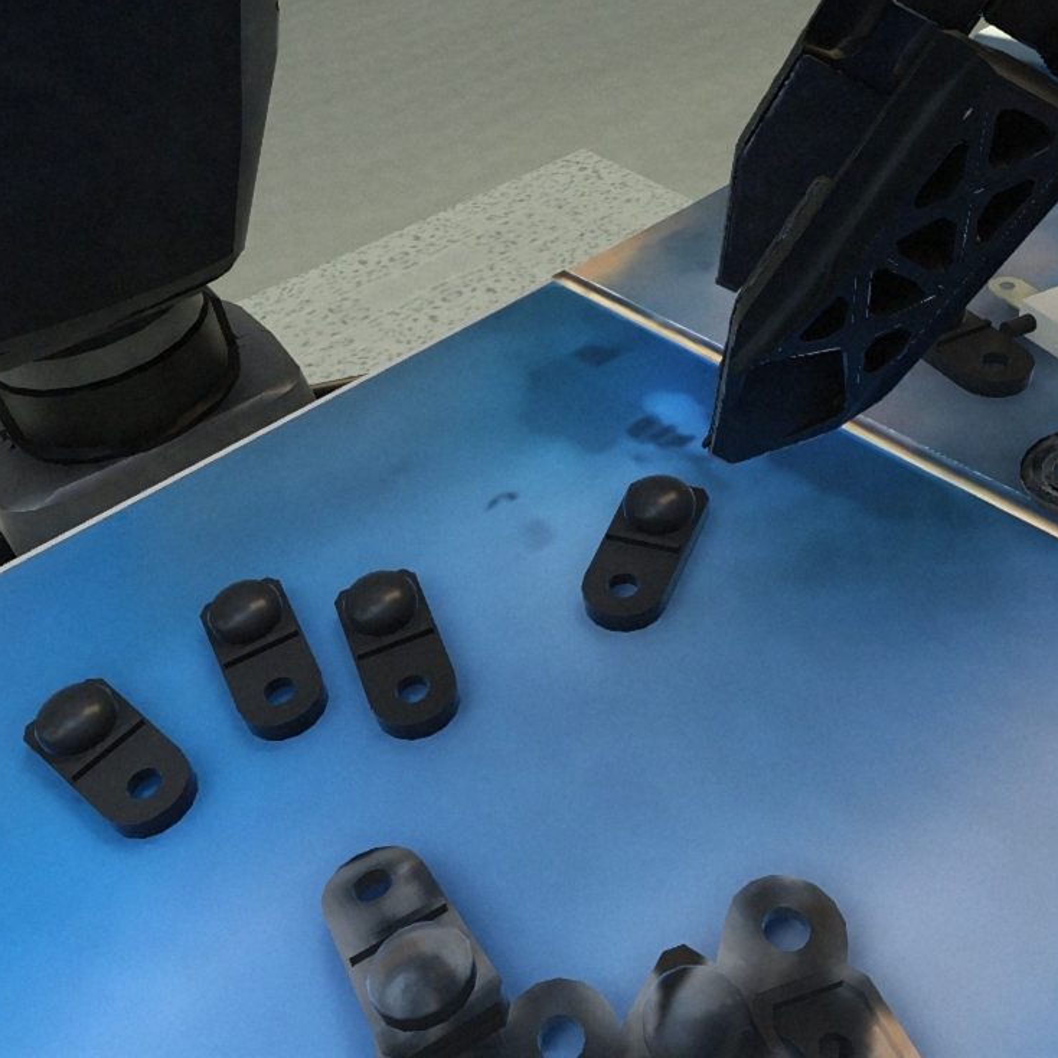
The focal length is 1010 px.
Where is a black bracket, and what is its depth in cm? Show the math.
Location: (650, 536)
Opposite edges: (604, 535), (683, 572)
Size in pixels = √((683 − 604)² + (572 − 535)²) = 87 px
True size ≈ 2.0 cm
Depth = focal length × true size / size in pixels = 1010 × 2.0 / 87 = 23.2 cm
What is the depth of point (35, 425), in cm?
37.8
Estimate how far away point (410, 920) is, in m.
0.16
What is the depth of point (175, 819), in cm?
19.8
